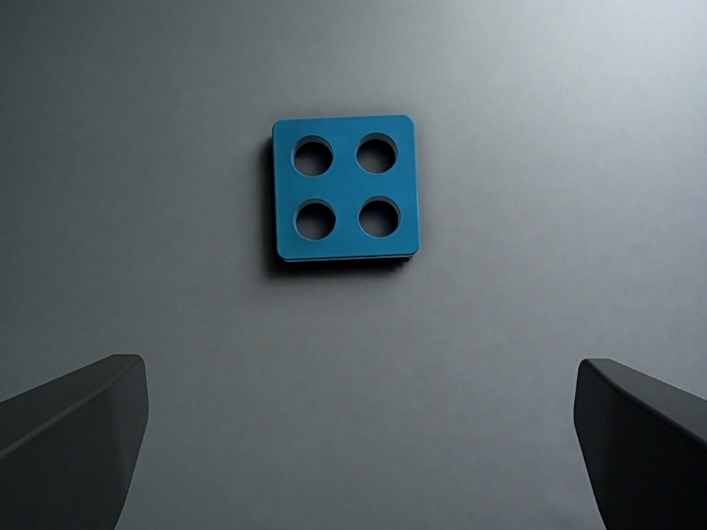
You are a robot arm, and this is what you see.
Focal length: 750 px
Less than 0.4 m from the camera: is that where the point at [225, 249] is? yes
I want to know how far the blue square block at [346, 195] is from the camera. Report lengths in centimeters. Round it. ~23 cm
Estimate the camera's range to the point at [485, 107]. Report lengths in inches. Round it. ~10 in
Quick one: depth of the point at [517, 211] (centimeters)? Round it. ~24 cm
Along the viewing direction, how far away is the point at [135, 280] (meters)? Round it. ~0.24 m
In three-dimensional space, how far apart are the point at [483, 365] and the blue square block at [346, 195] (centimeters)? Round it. ~7 cm
